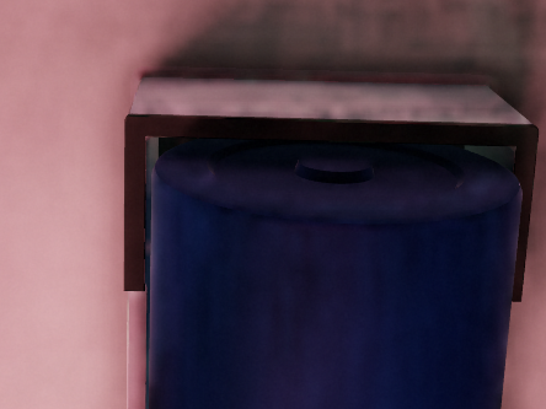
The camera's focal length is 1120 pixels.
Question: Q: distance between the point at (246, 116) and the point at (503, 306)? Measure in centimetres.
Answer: 2.9 cm

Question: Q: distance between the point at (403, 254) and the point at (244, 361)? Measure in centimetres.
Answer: 1.6 cm

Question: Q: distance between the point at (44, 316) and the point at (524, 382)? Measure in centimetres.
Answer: 5.7 cm

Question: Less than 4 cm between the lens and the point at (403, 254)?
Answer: no

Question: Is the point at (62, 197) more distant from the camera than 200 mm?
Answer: no

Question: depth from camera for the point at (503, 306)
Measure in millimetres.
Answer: 97 mm

